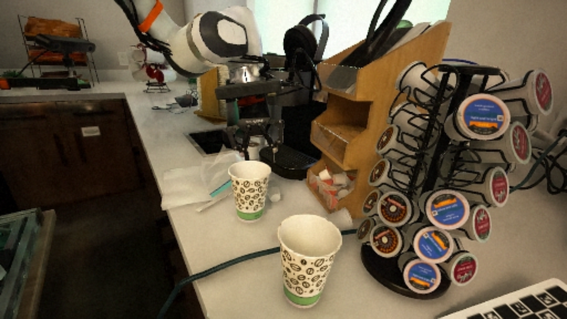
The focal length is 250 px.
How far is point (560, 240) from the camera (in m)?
0.532
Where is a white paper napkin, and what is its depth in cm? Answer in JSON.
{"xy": [179, 179], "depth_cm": 67.3}
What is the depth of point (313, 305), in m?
0.366
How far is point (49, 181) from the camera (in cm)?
175.5
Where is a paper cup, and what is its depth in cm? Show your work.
Pixel: (312, 251)
Edges: (306, 214), (317, 302)
Size in pixels = sqrt((317 - 306)^2 + (302 - 214)^2) = 89 px
True size: about 12.9 cm
Depth = focal length * true size / size in pixels = 250 * 12.9 / 89 = 36.2 cm
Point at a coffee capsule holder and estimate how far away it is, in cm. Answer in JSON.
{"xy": [390, 265], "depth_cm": 42.0}
